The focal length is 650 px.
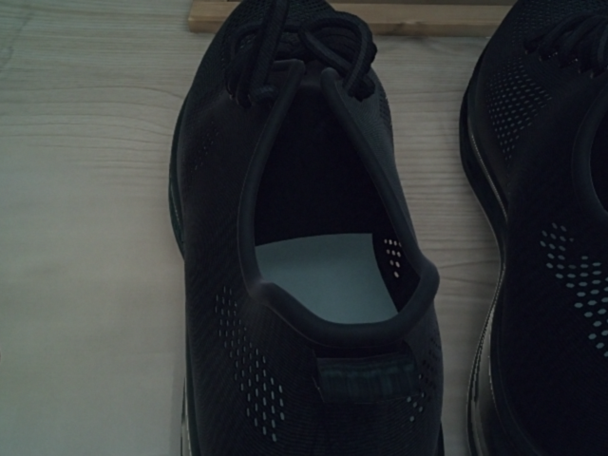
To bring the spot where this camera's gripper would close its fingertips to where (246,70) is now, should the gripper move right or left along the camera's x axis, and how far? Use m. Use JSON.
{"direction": "left", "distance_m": 0.020}

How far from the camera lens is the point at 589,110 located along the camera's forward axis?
0.606 ft

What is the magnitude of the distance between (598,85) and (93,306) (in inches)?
7.92

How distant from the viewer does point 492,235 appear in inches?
11.33

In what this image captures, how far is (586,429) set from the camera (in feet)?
0.553

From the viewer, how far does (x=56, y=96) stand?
35.3cm

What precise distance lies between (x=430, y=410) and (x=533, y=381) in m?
0.042

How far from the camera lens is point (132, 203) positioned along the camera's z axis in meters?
0.301

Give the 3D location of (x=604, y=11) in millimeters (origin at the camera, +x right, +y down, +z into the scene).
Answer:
(116, -83, 253)

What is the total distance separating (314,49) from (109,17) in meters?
0.249

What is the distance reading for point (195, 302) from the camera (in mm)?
196

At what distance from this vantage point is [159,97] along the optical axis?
0.352m

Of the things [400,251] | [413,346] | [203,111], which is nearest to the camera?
[413,346]

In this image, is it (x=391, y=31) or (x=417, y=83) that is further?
(x=391, y=31)

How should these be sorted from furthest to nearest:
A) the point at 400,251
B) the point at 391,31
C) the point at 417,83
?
the point at 391,31, the point at 417,83, the point at 400,251

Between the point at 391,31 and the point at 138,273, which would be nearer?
the point at 138,273

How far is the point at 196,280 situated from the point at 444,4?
278 millimetres

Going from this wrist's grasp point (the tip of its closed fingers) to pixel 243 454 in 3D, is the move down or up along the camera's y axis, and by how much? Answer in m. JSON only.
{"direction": "down", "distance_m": 0.045}

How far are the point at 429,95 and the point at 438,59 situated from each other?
3.4 cm

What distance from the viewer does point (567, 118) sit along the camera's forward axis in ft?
0.648

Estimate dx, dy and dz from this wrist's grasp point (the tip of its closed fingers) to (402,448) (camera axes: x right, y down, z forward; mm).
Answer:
(21, 44, 83)

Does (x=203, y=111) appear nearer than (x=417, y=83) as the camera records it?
Yes

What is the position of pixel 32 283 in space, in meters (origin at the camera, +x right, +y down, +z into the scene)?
(-0.114, 0.023, 0.272)

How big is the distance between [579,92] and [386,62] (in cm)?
18.3

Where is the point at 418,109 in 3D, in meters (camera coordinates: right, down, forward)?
(0.060, -0.062, 0.344)

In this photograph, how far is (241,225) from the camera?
17.8 centimetres

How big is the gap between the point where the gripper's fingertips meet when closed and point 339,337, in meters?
0.047
